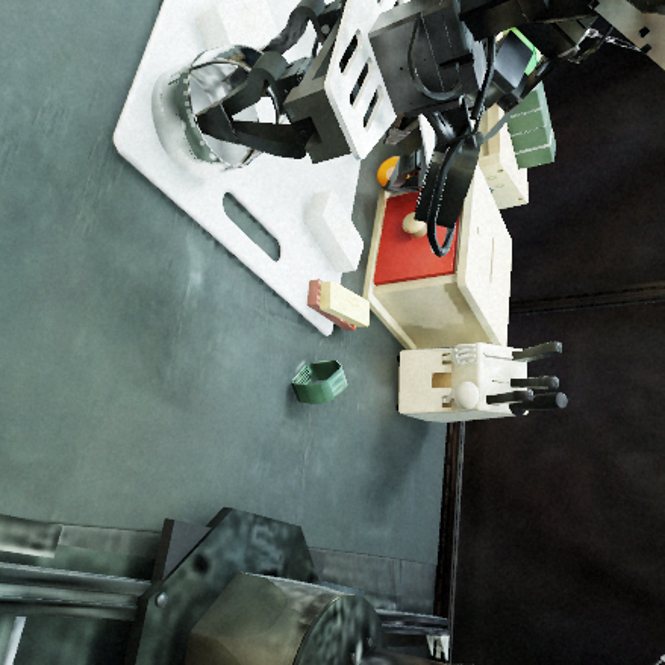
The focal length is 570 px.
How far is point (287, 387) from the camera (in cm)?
48.8
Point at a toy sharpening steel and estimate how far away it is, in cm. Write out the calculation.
Pixel: (549, 400)
Edges: (509, 408), (566, 398)
Apparent span = √((566 - 509)² + (408 - 398)²) = 58 px
Real span ≈ 5.8 cm
Depth = focal length × real span / apparent span = 570 × 5.8 / 58 = 57.0 cm
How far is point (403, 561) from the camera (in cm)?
65.8
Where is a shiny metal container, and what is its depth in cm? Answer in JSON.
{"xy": [182, 147], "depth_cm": 36.8}
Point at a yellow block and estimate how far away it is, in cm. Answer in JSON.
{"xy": [350, 305], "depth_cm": 52.8}
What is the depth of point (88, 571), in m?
0.321
